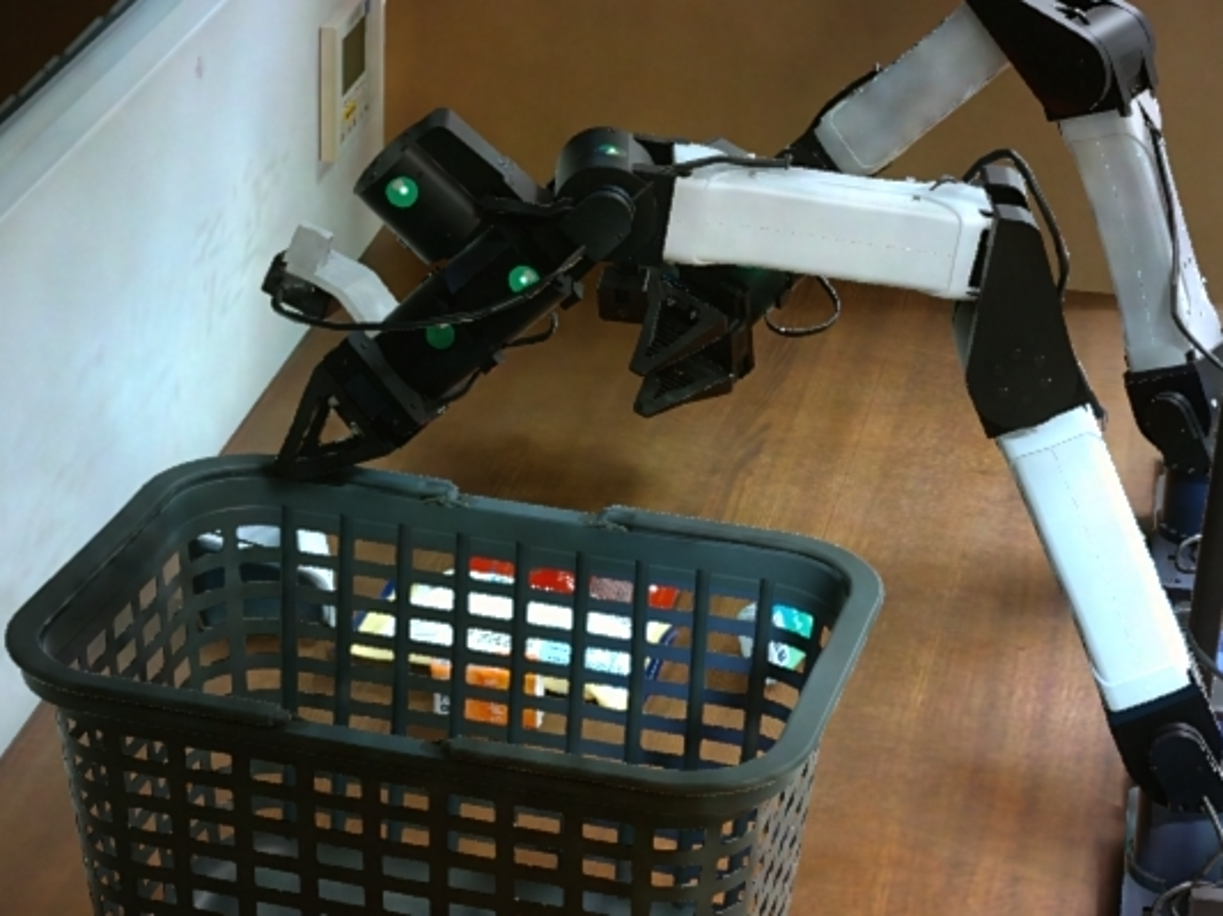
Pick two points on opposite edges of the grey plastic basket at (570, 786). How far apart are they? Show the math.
True size ~ 42.4 cm
Edges: (25, 684), (846, 684)
Size in pixels = 846 - 25 = 821 px
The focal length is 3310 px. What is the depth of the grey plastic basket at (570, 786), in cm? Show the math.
Distance = focal length * true size / size in pixels = 3310 * 42.4 / 821 = 170.9 cm
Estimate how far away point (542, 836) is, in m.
1.675
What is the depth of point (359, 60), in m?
2.892
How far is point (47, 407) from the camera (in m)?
2.206
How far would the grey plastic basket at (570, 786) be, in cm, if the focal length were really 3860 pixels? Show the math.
Distance = focal length * true size / size in pixels = 3860 * 42.4 / 821 = 199.3 cm
